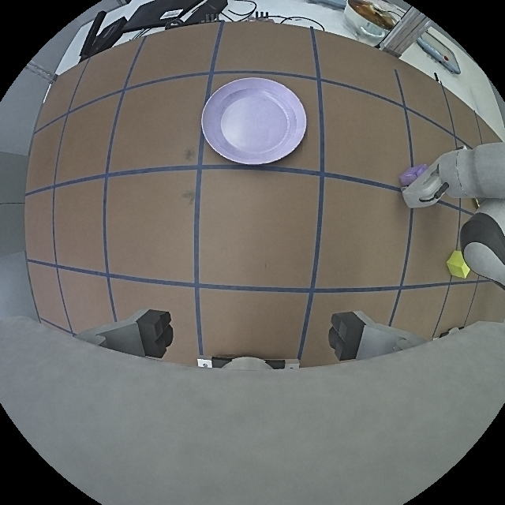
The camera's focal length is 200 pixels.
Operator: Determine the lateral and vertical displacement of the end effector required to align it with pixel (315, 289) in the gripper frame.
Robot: 133 mm to the right and 90 mm down
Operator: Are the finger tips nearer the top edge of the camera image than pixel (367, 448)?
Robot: yes
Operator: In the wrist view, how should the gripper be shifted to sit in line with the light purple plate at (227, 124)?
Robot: 52 mm to the left and 254 mm up
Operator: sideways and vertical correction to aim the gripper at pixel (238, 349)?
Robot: 34 mm to the left and 243 mm down
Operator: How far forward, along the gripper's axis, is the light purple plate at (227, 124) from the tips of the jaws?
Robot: around 301 mm
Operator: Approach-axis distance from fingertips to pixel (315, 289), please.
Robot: around 314 mm
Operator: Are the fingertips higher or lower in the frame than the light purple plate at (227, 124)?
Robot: lower
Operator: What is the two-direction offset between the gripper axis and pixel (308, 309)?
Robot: 123 mm to the right and 138 mm down
